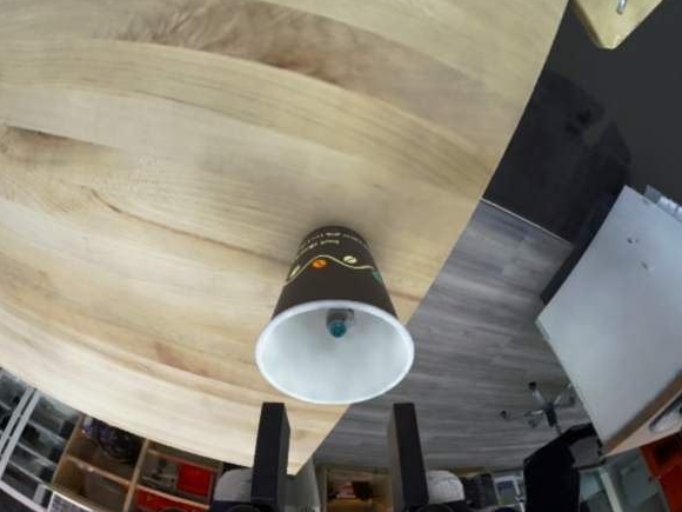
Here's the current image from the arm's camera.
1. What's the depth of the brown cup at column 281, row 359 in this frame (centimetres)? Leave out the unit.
20.0
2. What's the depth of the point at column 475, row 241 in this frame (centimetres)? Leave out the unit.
127.5
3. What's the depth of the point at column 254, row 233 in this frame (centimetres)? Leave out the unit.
25.1
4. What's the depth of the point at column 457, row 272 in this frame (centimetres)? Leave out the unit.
135.5
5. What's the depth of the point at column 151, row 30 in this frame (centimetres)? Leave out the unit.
16.1
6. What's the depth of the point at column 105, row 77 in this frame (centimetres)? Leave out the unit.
17.4
